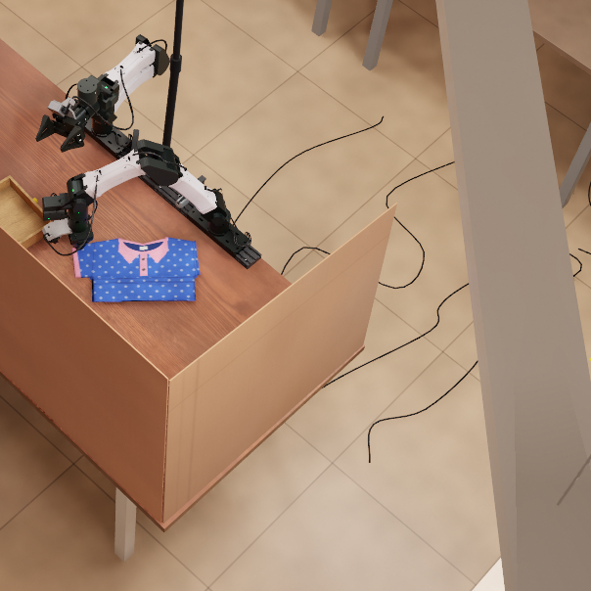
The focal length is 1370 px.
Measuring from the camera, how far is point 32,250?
395.4 cm

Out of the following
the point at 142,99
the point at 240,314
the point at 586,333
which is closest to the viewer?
the point at 240,314

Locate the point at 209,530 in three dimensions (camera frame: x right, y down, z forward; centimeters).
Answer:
(-27.2, 74.9, 435.0)

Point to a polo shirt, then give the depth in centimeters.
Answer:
(165,269), 396.7 centimeters

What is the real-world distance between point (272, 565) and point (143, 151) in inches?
55.92

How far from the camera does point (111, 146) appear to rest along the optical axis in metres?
4.152

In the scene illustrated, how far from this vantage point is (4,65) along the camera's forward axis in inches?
169.77

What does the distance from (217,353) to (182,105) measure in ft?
7.861

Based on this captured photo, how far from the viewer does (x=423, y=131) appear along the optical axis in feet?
17.504

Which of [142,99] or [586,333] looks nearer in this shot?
[586,333]

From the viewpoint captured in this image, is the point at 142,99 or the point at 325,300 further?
the point at 142,99

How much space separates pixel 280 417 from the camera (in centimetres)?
374.6

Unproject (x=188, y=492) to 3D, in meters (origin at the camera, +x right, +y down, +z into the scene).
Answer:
(-0.278, 0.512, 3.546)

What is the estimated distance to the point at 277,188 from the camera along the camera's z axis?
510.6cm

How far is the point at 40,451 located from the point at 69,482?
0.148m

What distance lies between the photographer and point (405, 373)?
4.747m

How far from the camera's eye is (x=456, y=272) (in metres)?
4.999

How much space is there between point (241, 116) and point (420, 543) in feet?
5.953
